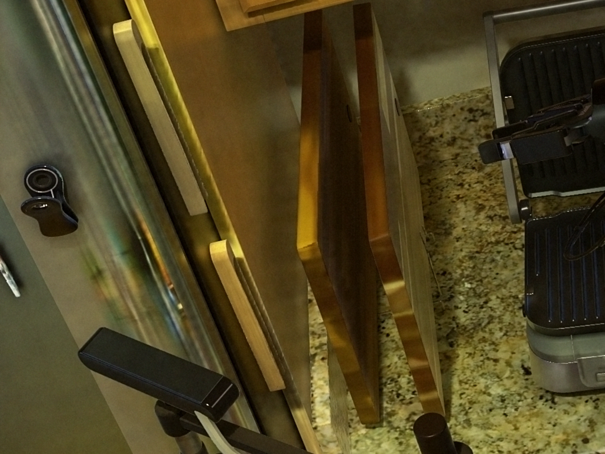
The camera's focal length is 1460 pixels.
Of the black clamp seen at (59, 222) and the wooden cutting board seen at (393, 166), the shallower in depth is the black clamp.
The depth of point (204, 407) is 121cm.
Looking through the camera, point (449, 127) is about 218cm away.
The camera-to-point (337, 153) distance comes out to 189cm.
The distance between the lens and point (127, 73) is 132cm.
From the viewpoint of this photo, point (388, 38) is 210cm away.
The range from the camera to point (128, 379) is 127cm.
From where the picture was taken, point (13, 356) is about 140cm away.
